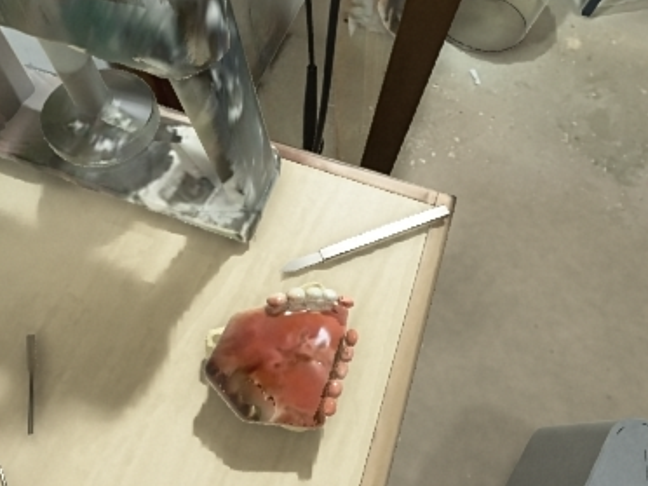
Looking through the camera, point [180, 32] is about 12.2 centimeters away.
Point [27, 364] lies at roughly 18.3 centimeters from the camera.
Taking depth into account, point [368, 232] and point [27, 364] are 17.8 centimeters apart.
